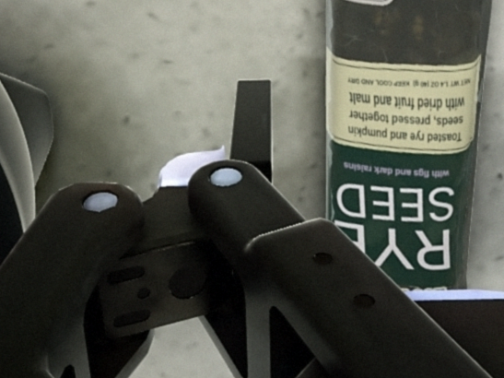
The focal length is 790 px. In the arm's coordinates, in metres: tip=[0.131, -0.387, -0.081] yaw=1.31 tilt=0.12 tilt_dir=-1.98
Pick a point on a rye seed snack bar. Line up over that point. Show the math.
Rye seed snack bar: pixel (406, 148)
Where the gripper would land: (412, 86)
Error right in the image ≈ -0.001 m
Error up in the image ≈ -0.017 m
Image right, in the arm's axes = (cos(yaw), sin(yaw)) = (cos(1.31), sin(1.31)) = (0.258, 0.966)
Image up, in the arm's axes = (-sin(yaw), cos(yaw)) = (-0.966, 0.258)
Move = error right × image right + error up × image up = -0.001 × (0.258, 0.966) + (-0.017) × (-0.966, 0.258) = (0.016, -0.005) m
Target = tip + move = (0.131, -0.387) + (0.016, -0.005) = (0.147, -0.392) m
Distance to move = √(0.016² + (-0.005)²) = 0.017 m
Lined up before moving (within 0.02 m)? 0.017 < 0.02, so yes
